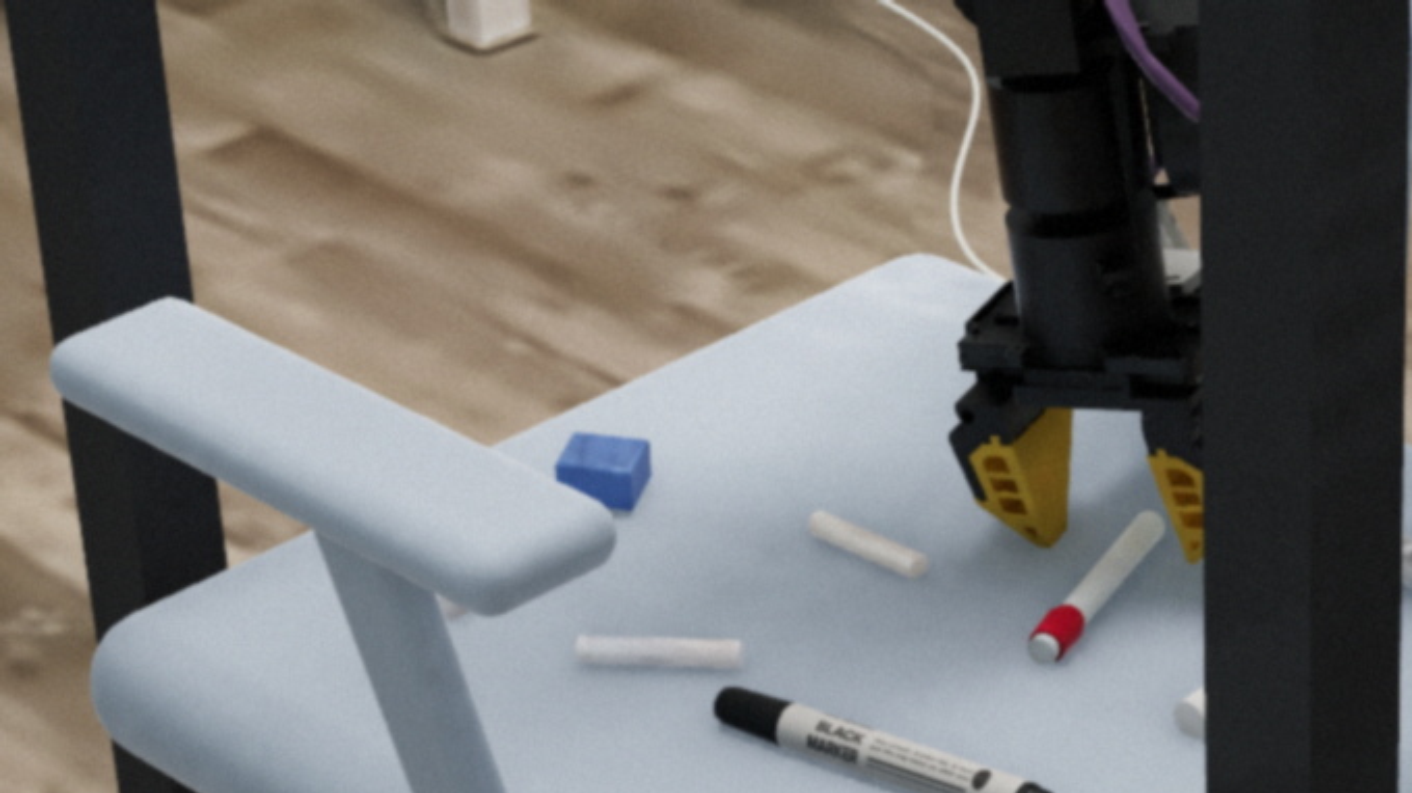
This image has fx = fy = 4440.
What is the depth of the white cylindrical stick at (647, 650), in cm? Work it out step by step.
Actual size ≈ 6.3 cm
Opposite edges: (575, 648), (743, 654)
Size in the image = sqrt((743 - 575)^2 + (654 - 648)^2) = 168 px
Depth = focal length * actual size / size in the image = 4440 * 6.3 / 168 = 166.5 cm
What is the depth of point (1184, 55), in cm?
159.4
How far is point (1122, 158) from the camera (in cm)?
162.0
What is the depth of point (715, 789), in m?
1.577
